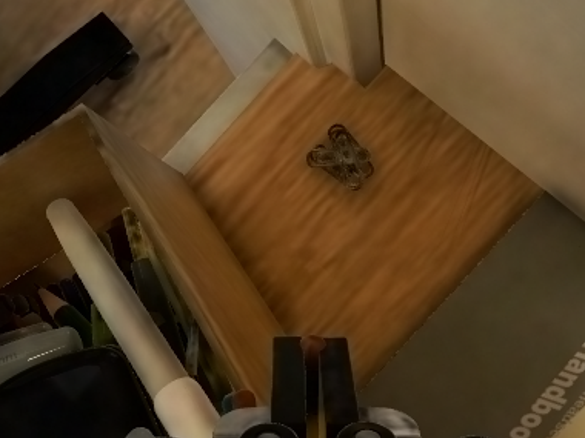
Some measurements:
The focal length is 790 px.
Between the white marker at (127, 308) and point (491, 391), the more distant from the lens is point (491, 391).
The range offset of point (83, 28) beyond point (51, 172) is 800 mm.
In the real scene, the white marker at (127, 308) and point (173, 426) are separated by 46 mm, point to point.
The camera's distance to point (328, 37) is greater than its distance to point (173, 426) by 75 mm.
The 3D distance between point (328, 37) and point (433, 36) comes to 55 mm.
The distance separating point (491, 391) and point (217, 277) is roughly 122 mm.
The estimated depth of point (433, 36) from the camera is 280 mm.
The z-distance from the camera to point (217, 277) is 288 mm.
